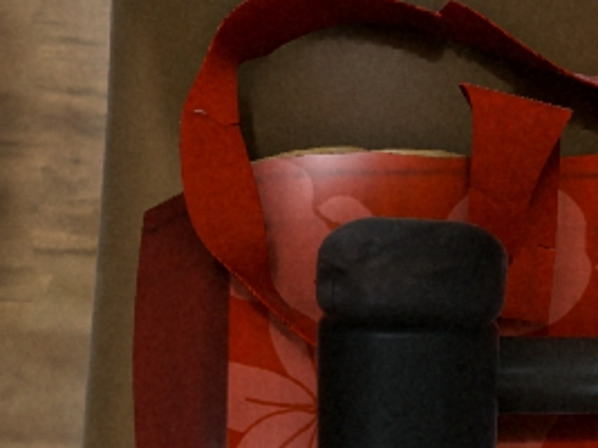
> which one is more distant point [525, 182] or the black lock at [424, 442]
Point [525, 182] is the more distant one.
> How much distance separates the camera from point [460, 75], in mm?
I'd say 176 mm.
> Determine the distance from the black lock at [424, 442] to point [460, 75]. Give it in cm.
The distance is about 11 cm.
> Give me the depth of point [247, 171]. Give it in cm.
About 15 cm.
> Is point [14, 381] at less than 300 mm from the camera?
no
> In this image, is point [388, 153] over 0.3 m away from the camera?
no
